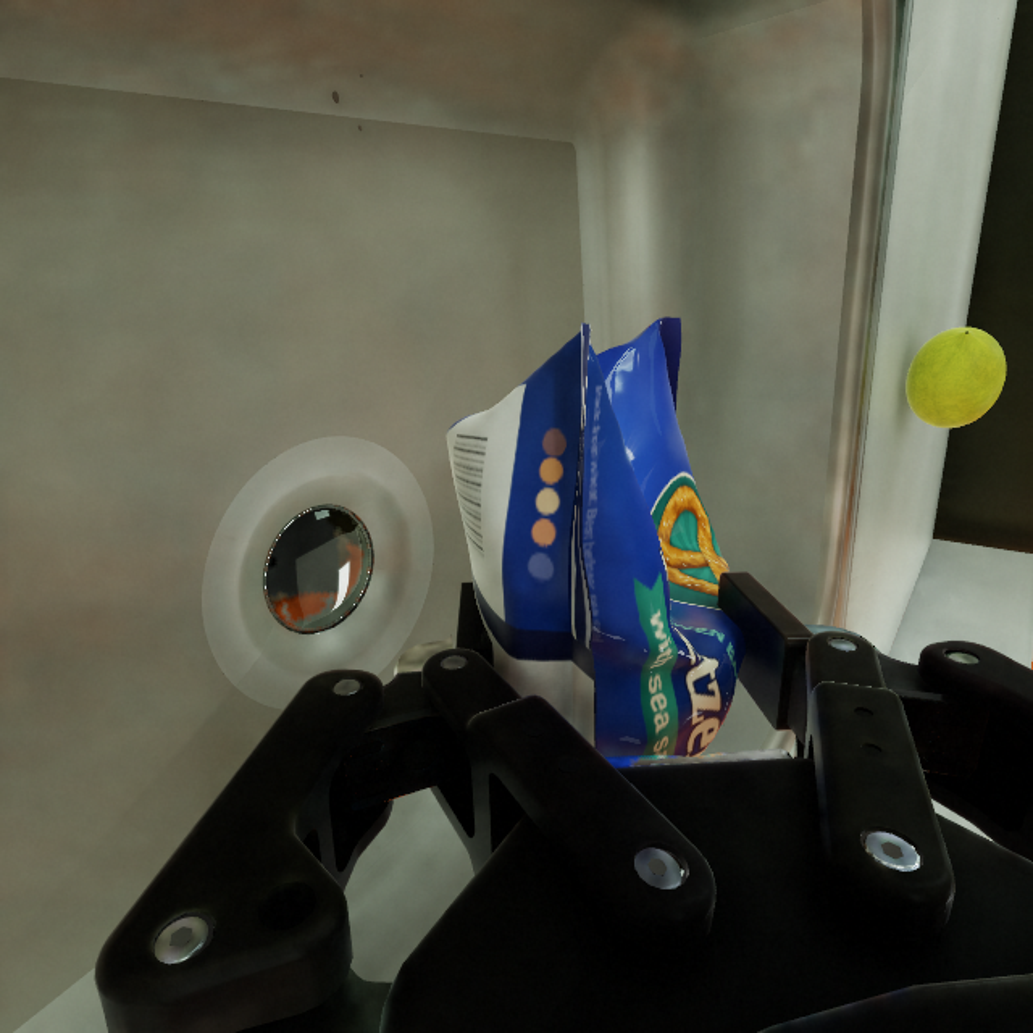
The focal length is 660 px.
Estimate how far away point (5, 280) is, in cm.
13.6
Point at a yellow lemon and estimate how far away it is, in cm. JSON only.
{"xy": [949, 384], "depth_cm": 38.0}
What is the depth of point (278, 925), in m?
0.072
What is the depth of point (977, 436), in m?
0.740
